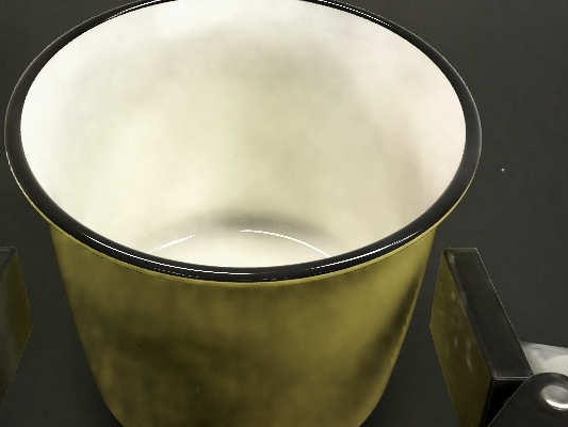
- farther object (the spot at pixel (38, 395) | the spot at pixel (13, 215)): the spot at pixel (13, 215)
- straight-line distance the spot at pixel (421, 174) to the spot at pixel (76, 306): 3.2 inches
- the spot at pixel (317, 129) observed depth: 7.9 inches
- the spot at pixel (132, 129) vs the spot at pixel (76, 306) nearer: the spot at pixel (76, 306)
